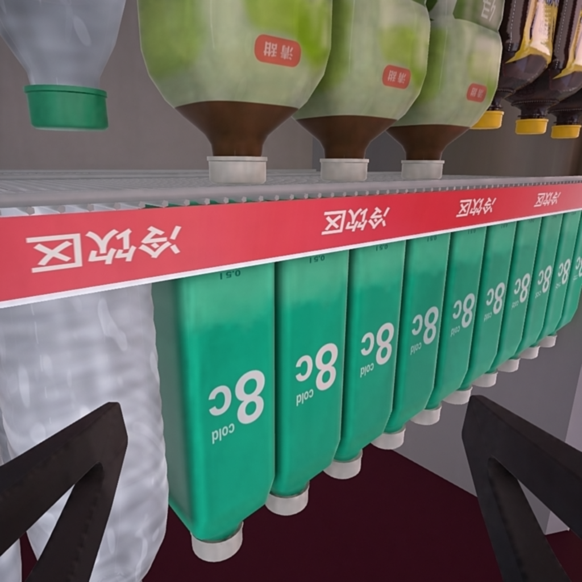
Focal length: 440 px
deeper object, the spot at pixel column 86, row 107 vs the spot at pixel column 520, row 32 ... spot at pixel column 520, row 32
deeper object, the spot at pixel column 163, row 90 vs the spot at pixel column 376, row 428 ... spot at pixel column 376, row 428
deeper object, the spot at pixel column 456, row 331 vs the spot at pixel column 489, row 454 ... spot at pixel column 456, row 331
